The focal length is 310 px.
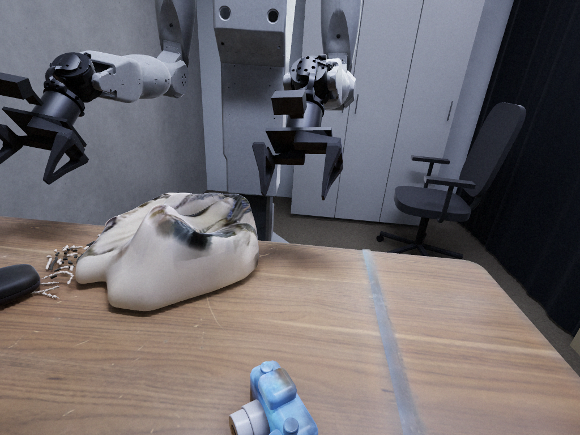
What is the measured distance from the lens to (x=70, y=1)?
1.378m

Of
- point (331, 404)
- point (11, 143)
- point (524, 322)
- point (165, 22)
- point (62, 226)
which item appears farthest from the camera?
point (165, 22)

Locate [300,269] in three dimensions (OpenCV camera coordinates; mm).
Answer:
(18, 89, 529)

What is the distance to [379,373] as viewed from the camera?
34.8 cm

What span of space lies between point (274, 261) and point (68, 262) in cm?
32.6

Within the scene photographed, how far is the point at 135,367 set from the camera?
33.6 cm

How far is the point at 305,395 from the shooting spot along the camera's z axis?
0.319m

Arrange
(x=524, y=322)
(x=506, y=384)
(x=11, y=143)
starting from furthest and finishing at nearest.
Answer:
(x=11, y=143) → (x=524, y=322) → (x=506, y=384)

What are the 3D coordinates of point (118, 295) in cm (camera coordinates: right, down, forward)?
(-22.3, 10.1, 40.1)

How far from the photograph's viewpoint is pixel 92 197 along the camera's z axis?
1.626m

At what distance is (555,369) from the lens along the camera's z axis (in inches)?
14.55

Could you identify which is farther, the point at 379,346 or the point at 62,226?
the point at 62,226

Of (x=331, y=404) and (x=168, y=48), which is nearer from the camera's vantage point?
(x=331, y=404)

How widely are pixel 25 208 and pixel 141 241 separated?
1196 millimetres

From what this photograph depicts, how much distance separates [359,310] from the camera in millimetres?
443

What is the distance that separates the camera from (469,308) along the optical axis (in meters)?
0.462

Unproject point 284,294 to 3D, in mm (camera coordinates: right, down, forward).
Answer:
(-9, 116, 464)

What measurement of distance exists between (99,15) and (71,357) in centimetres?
184.1

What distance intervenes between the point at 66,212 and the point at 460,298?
1656 mm

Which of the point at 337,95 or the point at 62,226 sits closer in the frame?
the point at 337,95

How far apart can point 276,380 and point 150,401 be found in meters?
0.138

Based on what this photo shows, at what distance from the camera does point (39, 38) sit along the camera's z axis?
1245 millimetres

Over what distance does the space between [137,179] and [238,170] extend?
4.373 ft
